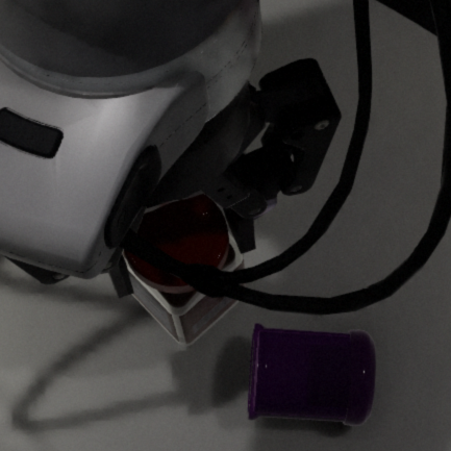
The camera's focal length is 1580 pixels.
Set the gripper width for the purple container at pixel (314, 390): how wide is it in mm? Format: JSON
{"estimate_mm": 47}
